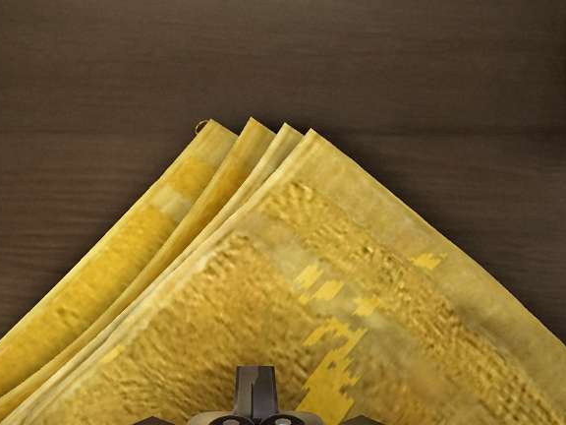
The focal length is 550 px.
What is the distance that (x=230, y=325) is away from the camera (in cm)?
18.2

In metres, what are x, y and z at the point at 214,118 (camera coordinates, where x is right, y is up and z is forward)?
(-0.026, 0.036, 0.209)

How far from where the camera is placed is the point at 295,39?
215mm

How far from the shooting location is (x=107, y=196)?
0.202 m

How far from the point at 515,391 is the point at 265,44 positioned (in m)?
0.149

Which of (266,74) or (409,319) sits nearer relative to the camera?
(409,319)

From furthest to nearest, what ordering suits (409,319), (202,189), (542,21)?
(542,21) > (202,189) > (409,319)

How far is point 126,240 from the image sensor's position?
7.58 inches

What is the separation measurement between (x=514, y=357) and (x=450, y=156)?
7.4 centimetres

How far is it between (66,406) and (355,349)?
9.7 centimetres

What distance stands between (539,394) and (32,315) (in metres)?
0.167

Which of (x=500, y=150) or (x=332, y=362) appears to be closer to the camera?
(x=332, y=362)

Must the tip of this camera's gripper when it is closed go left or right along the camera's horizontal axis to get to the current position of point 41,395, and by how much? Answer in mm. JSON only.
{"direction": "left", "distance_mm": 71}

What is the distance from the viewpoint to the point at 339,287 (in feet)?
0.604

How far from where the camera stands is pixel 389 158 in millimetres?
209

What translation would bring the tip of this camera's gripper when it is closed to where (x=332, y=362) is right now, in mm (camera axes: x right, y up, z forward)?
(25, 11, 2)

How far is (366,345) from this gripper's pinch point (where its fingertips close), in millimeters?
39

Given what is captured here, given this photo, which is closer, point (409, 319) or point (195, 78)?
point (409, 319)

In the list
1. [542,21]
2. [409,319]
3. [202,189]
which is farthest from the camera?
[542,21]

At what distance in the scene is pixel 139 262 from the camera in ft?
0.635

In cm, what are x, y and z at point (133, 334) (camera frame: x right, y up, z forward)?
(-4.9, -4.0, 17.9)

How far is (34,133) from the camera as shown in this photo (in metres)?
0.205

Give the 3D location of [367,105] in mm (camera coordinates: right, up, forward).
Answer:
(32, 40, 212)

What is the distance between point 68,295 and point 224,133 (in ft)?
0.263

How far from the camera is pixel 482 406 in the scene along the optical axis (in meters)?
0.179

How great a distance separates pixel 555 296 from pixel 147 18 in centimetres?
18.4
